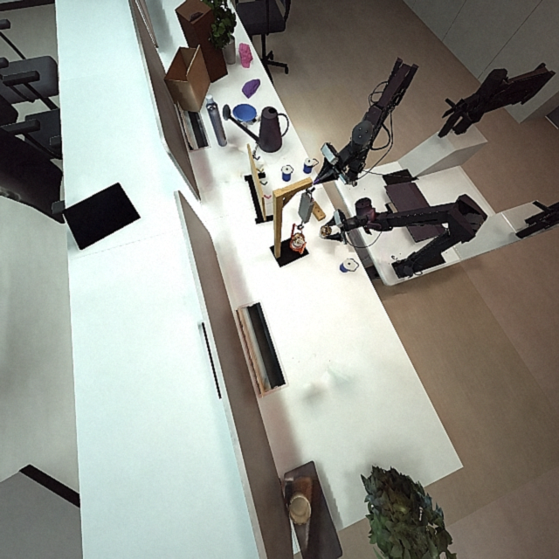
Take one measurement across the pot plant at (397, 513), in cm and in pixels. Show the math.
Real size ≈ 21.9 cm
Edge pixels: (366, 517), (441, 509)
Size in the image = sqrt((441 - 366)^2 + (517 - 509)^2) = 75 px
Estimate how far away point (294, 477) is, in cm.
62.5
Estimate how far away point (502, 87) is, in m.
0.763
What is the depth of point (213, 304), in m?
0.553
